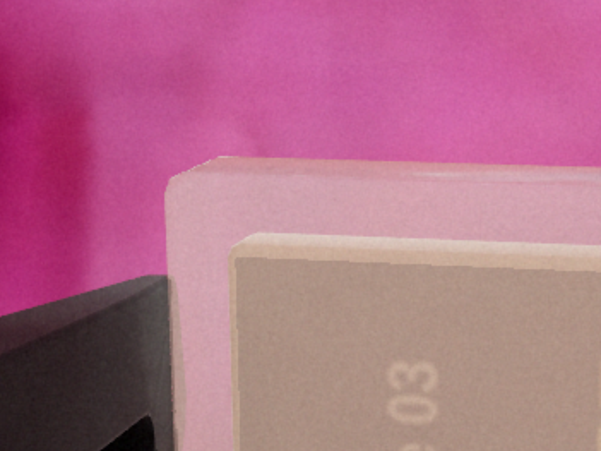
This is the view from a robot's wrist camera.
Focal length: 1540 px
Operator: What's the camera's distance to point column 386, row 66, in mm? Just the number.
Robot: 168
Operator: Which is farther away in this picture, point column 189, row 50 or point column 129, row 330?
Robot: point column 189, row 50
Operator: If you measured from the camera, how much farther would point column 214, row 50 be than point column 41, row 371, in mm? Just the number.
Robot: 75
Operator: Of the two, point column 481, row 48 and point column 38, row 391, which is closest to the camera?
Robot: point column 38, row 391
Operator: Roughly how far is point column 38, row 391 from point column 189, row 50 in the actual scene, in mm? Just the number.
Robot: 81
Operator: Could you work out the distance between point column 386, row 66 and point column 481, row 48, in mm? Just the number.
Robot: 11
